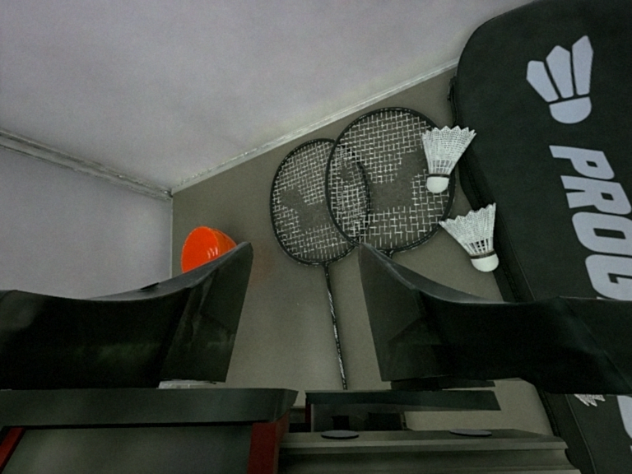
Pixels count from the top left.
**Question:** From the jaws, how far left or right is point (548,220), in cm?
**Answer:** right 27.9

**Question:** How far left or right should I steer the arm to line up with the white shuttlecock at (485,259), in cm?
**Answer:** right 22.0

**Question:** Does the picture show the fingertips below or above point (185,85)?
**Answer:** below

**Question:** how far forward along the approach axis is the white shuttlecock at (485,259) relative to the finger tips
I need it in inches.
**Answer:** 2.1

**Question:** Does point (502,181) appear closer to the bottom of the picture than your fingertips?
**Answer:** no

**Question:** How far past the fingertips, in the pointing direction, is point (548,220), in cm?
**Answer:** 8.0

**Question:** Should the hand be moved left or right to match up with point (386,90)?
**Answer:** right

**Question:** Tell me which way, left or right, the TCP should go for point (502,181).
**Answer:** right

